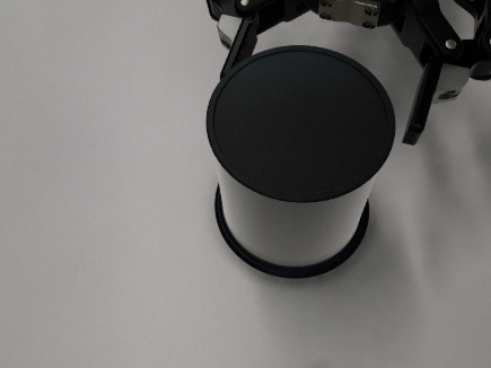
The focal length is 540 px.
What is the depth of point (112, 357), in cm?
30.0
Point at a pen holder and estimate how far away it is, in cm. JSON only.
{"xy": [306, 163], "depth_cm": 23.3}
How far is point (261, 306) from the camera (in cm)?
30.3
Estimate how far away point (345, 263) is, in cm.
30.8
